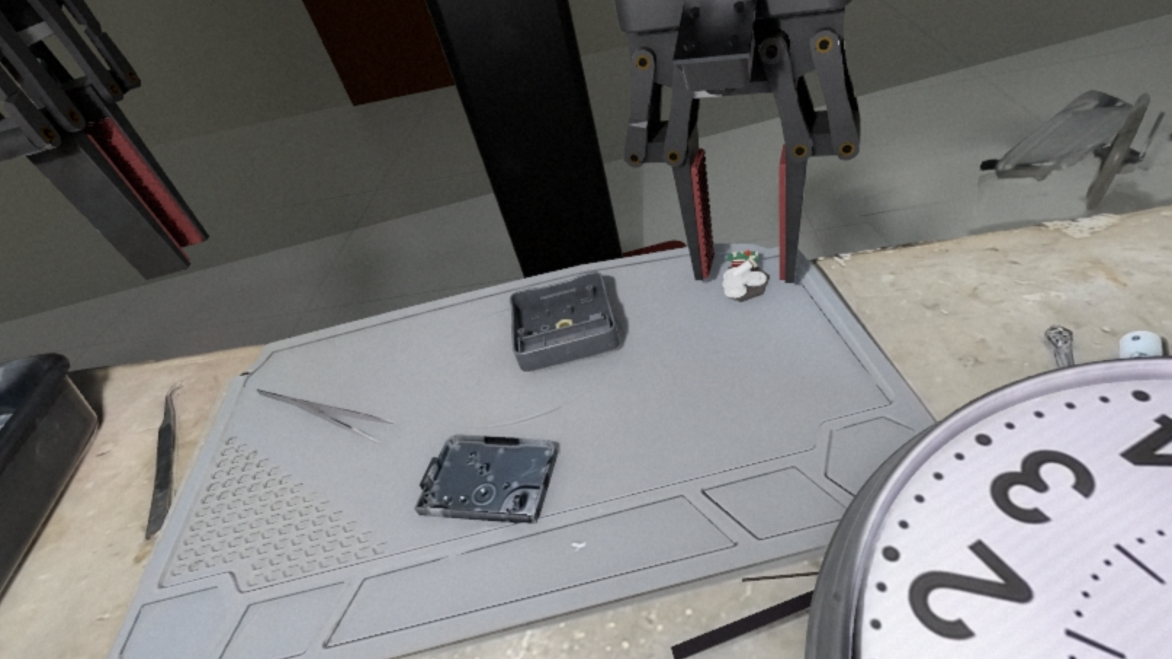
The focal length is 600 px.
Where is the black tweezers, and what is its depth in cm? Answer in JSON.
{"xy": [167, 495], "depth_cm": 30.8}
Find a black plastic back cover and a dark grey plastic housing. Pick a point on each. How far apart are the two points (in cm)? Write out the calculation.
Black plastic back cover: at (506, 482), depth ~ 26.9 cm
Dark grey plastic housing: at (578, 298), depth ~ 35.7 cm
Difference across the image ~ 9.3 cm
Depth difference = 35.7 - 26.9 = 8.8 cm
Straight-line distance = sqrt(difference across the image**2 + depth difference**2) = sqrt(9.3**2 + 8.8**2) = 12.8 cm
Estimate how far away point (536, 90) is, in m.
0.737
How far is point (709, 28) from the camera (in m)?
0.216
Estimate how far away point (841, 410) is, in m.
0.267
